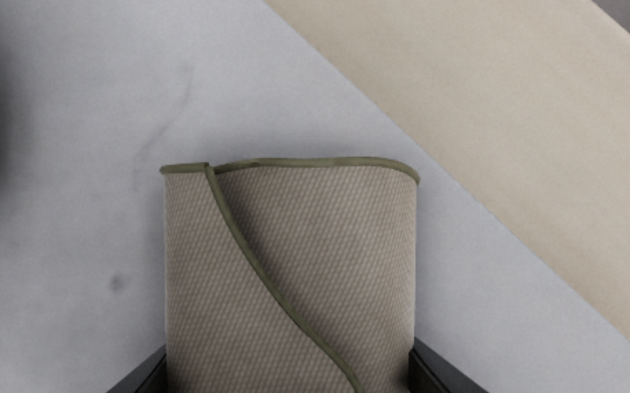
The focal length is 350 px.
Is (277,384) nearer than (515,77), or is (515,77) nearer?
(277,384)

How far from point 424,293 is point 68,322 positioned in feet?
0.364

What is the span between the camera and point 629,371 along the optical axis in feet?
0.341

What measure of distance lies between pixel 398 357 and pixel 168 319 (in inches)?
2.11

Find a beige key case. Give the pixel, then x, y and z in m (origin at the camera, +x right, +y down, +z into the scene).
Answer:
(256, 379), at (-0.013, 0.040, 0.073)

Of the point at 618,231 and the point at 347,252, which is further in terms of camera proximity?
the point at 618,231

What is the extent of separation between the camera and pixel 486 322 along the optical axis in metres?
0.104

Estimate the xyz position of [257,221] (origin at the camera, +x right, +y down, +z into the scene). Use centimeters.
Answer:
(-1.3, 0.6, 8.0)

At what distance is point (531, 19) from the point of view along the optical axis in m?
0.128

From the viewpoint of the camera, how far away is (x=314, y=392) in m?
0.071

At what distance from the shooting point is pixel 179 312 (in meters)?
0.075

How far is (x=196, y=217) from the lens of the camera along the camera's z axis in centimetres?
7.4

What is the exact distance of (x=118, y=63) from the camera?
0.108 metres

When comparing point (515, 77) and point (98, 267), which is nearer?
point (98, 267)

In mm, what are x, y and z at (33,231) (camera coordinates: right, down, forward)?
(-90, 11, 105)

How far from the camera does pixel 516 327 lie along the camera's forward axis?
104 millimetres

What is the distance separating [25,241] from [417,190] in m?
0.123

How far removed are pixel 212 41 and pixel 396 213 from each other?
7.5cm
